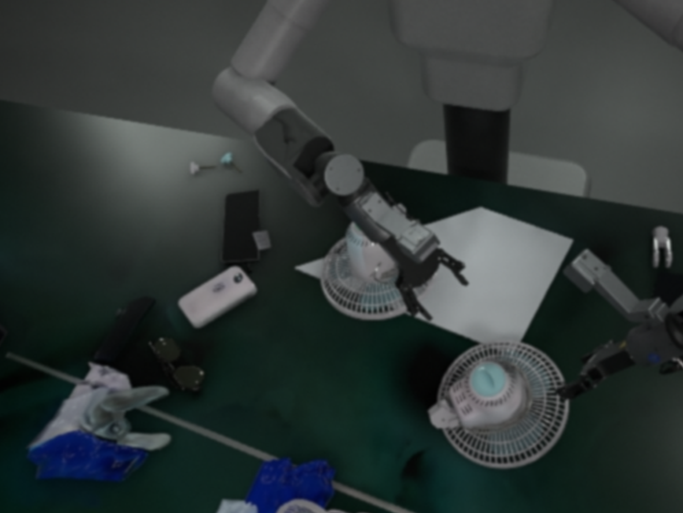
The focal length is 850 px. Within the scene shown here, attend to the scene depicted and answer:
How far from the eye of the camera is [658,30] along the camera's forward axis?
1.188 metres

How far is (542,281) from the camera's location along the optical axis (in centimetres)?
151.6

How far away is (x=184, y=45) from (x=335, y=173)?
1915mm

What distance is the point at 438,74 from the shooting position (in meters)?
1.473

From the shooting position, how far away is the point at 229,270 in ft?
5.255

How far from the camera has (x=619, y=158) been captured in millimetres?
2473

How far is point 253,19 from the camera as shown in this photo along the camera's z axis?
9.663 feet

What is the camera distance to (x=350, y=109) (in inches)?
106.36

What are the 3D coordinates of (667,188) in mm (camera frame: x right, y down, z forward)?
(917, -191, 2405)

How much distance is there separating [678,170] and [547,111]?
41.6 cm

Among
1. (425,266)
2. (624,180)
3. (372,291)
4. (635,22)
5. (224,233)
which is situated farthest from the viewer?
(635,22)

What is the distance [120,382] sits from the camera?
154.5cm

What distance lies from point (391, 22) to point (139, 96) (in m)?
1.670

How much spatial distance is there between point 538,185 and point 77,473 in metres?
1.325

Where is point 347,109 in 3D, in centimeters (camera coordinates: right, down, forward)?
(2.0, -46.9, 270.3)

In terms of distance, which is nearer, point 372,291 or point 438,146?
point 372,291

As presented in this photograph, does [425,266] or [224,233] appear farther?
[224,233]
